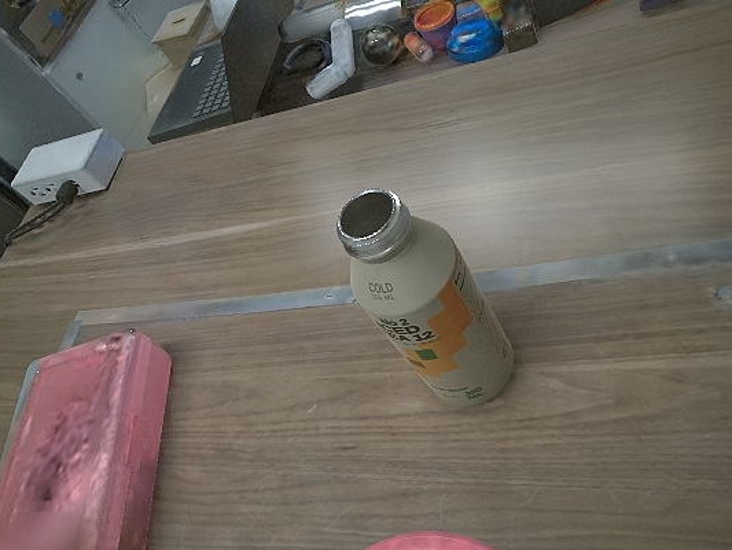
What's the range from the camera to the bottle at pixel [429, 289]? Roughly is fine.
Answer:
0.34 m.
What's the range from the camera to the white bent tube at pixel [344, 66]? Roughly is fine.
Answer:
0.89 m.
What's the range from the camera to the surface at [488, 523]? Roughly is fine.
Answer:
0.40 m.
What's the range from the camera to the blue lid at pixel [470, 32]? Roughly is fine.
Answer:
0.84 m.
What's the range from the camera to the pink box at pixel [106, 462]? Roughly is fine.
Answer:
0.49 m.
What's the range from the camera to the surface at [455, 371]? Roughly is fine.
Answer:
0.40 m.
